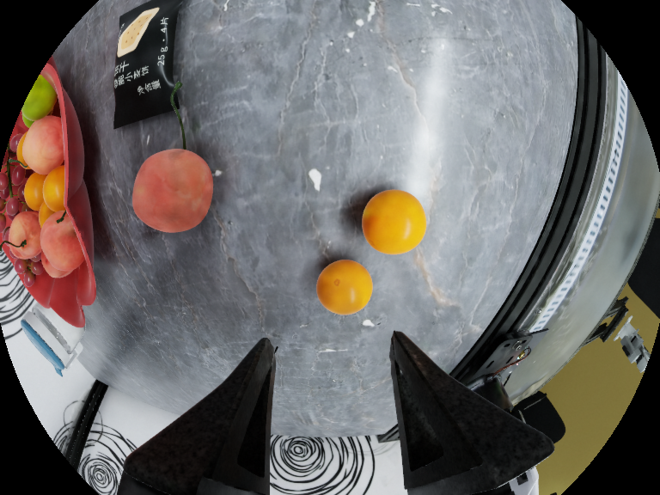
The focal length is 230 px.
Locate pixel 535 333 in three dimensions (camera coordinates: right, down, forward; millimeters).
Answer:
(275, 115, 210)

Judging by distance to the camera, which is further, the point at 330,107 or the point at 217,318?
the point at 217,318

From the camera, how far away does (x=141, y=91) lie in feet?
0.248

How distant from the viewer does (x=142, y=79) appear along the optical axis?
2.76 inches

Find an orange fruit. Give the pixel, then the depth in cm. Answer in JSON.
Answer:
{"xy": [388, 232], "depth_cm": 10.2}

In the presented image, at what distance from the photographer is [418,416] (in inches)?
2.88

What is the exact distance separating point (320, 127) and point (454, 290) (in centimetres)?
15.1

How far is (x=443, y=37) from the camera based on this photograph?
0.256 feet

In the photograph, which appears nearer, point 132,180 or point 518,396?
point 132,180

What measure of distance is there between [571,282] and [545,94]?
22.8 centimetres

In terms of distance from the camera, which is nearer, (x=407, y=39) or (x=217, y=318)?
(x=407, y=39)

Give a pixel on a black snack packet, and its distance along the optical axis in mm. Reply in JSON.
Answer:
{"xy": [133, 97], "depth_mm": 77}

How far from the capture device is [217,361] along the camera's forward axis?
20.0 cm

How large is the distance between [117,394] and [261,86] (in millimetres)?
737

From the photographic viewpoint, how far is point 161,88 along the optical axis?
0.260 ft

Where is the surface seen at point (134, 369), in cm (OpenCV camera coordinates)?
(-29.3, 18.2, 22.8)

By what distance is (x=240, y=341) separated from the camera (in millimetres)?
182

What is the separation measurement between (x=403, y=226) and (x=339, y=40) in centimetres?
9.7

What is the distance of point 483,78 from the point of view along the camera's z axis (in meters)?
0.088

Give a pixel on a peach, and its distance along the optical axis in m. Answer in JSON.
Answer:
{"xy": [183, 186], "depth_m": 0.082}
